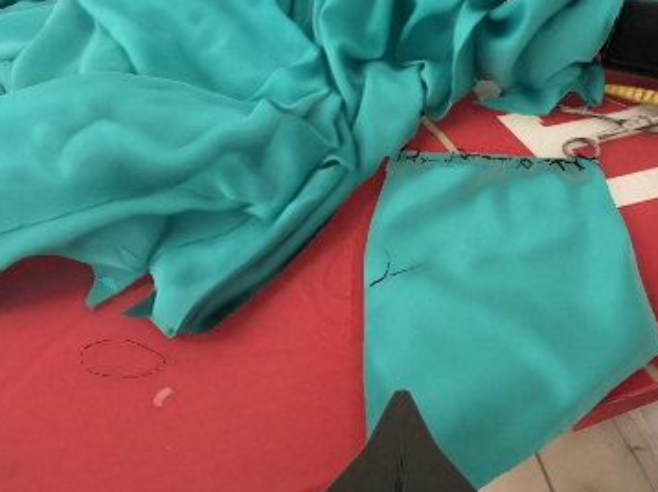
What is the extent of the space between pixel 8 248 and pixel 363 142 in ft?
0.571

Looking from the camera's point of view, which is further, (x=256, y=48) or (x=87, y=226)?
(x=256, y=48)

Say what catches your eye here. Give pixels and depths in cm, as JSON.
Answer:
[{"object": "silver scissors", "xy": [653, 125], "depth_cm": 20.4}]

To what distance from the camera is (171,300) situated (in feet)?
0.620

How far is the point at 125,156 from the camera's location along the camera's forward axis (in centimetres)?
20.4

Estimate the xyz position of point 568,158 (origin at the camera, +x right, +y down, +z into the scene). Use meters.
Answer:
(0.151, -0.056, 0.201)

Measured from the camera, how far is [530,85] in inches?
9.42

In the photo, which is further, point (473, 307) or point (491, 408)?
point (473, 307)

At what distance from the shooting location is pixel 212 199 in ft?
0.697

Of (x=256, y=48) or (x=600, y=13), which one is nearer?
(x=600, y=13)

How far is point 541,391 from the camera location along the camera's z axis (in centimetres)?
12.3

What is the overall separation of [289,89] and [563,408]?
0.241 metres

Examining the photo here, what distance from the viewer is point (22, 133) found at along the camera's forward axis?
0.228 meters

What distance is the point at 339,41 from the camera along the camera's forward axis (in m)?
0.256

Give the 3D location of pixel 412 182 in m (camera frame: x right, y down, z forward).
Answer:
(0.053, -0.037, 0.212)

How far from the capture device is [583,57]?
0.214 m

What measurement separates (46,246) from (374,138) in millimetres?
166

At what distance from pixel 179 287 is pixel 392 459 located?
160 mm
